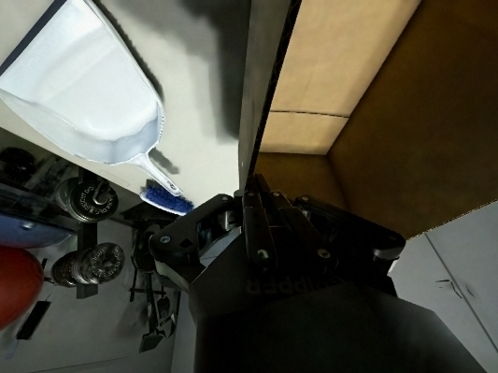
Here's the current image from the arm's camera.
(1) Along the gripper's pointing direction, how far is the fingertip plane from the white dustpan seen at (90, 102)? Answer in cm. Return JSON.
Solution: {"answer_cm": 21.7}
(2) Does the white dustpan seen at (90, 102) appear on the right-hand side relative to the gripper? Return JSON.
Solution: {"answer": false}
